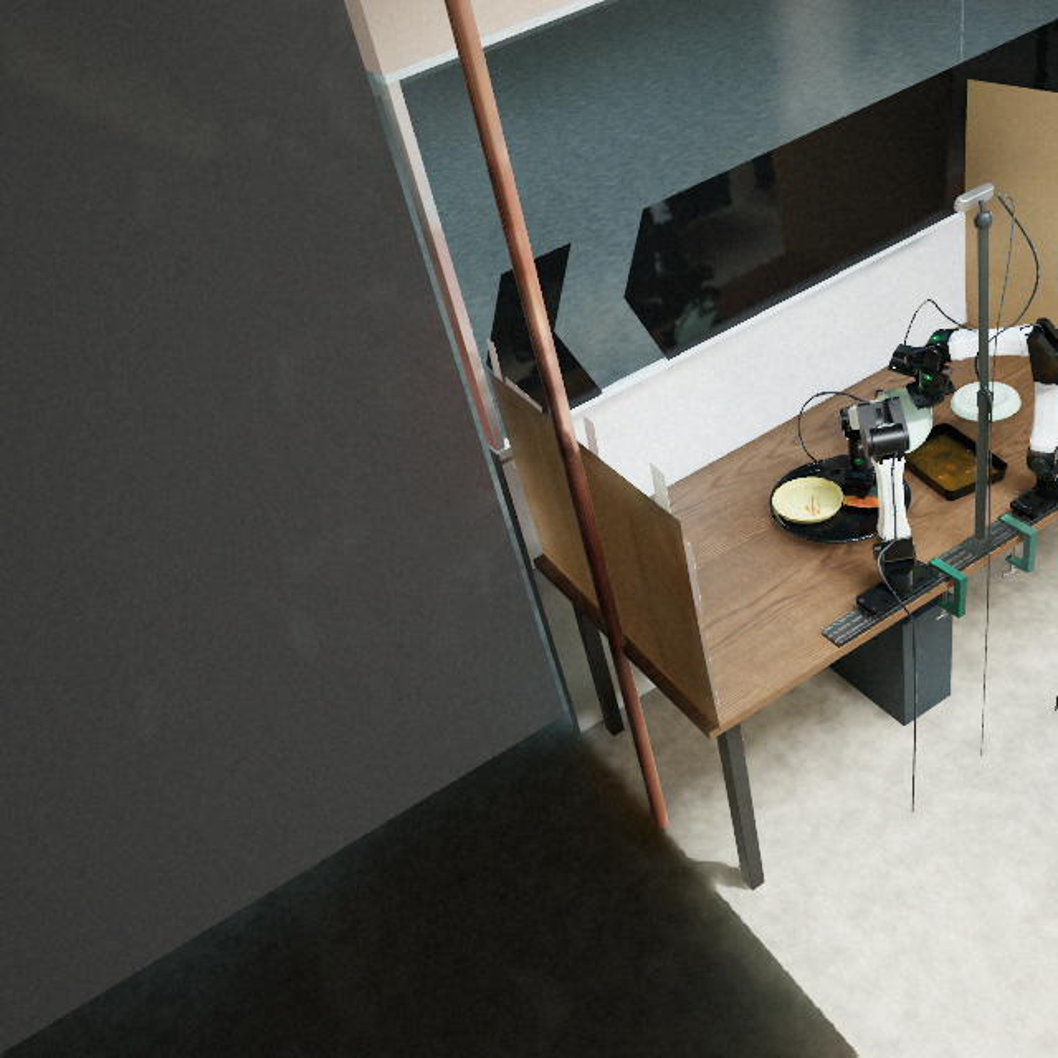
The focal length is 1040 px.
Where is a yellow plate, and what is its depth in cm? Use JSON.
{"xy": [814, 506], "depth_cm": 278.6}
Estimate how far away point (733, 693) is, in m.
2.358
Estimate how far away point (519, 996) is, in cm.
269.9
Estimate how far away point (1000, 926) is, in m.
2.556
